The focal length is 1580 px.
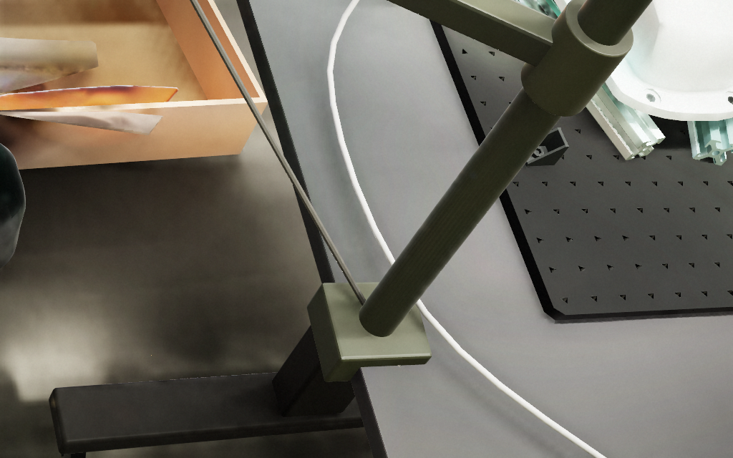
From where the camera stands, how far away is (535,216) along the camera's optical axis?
1.168m

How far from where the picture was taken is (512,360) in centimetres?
109.9

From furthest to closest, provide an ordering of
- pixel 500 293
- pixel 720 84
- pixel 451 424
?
1. pixel 720 84
2. pixel 500 293
3. pixel 451 424

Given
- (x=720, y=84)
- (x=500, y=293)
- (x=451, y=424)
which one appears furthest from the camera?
(x=720, y=84)

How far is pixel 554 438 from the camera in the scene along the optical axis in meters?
1.075

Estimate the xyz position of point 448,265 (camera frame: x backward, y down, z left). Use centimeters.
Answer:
(-112.5, 2.6, -5.8)

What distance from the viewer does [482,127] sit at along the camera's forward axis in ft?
3.935

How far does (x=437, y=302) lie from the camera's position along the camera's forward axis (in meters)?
1.102

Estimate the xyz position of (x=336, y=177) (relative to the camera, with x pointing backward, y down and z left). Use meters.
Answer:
(-1.131, -0.037, 0.022)

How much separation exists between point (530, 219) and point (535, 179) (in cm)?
3.9

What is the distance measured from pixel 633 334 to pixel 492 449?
0.170m

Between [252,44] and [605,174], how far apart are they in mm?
290

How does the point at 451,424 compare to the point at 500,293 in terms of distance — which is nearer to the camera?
the point at 451,424

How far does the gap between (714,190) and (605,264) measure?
0.486 ft

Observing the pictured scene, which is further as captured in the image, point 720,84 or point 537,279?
point 720,84

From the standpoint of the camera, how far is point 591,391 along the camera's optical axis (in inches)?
43.74

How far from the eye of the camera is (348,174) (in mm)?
1137

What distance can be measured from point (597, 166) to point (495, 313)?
175 mm

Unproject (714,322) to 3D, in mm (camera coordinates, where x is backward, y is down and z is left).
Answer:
(-1196, 71, -264)

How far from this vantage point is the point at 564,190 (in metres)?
1.195

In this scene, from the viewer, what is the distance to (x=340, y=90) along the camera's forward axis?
3.875ft

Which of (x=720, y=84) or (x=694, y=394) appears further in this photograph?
(x=720, y=84)

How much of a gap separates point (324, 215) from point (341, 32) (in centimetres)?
17.9
